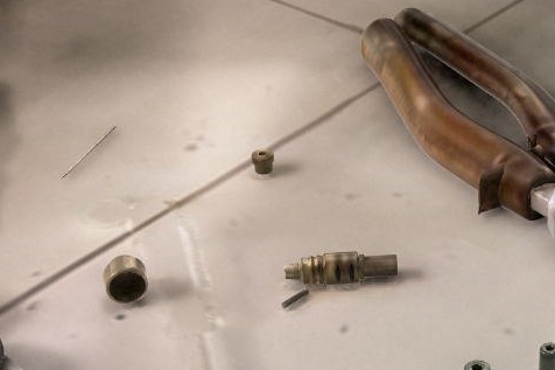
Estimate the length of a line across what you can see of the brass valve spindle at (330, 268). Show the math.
Actual size ≈ 3.5 cm
Edge pixels: (285, 272), (397, 264)
Apparent size = √((397 − 285)² + (272 − 264)²) = 112 px
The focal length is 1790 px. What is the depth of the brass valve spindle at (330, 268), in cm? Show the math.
Distance = focal length × actual size / apparent size = 1790 × 3.5 / 112 = 55.9 cm
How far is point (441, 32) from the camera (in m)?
0.67
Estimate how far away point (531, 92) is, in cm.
62.6
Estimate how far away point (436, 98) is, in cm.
62.1
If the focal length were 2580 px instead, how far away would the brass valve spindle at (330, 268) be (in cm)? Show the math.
Distance = focal length × actual size / apparent size = 2580 × 3.5 / 112 = 80.6 cm
